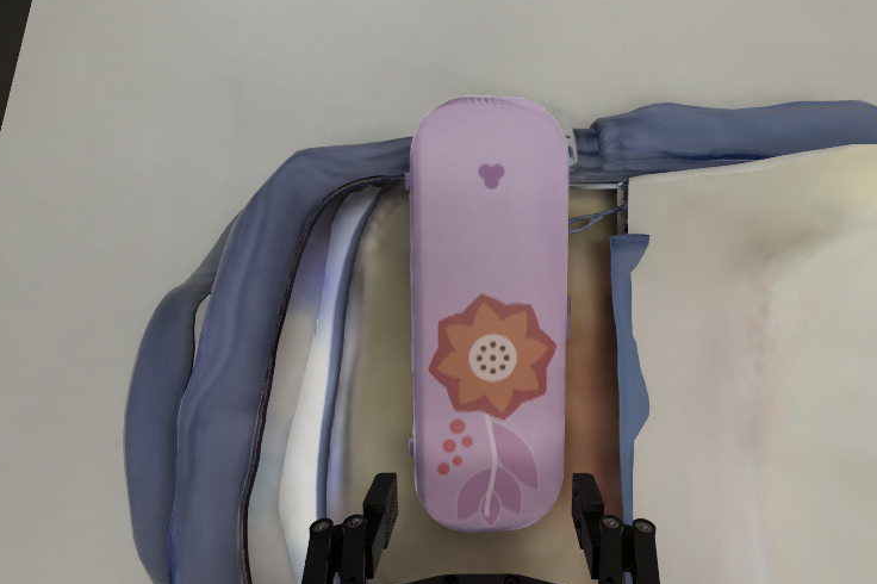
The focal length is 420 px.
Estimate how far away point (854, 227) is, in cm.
18.2
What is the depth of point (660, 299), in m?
0.207
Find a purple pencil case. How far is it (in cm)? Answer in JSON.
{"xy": [505, 229], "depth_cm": 20.5}
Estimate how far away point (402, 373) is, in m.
0.263
